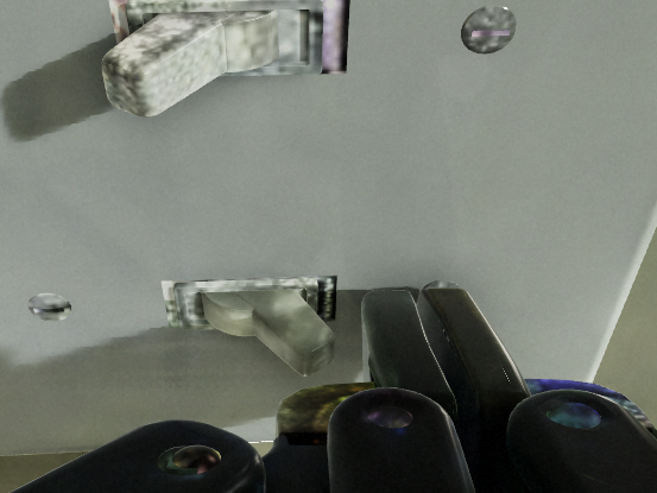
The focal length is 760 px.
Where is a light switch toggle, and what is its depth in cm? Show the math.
Location: (234, 311)
Opposite edges: (224, 292), (334, 352)
Span in pixels = √((334 − 224)² + (352 − 292)²) = 125 px
Actual span ≈ 1.9 cm
Depth = focal length × actual span ÷ span in pixels = 760 × 1.9 ÷ 125 = 11.6 cm
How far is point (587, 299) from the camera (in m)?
0.121
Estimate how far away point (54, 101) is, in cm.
9.2
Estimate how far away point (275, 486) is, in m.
0.068
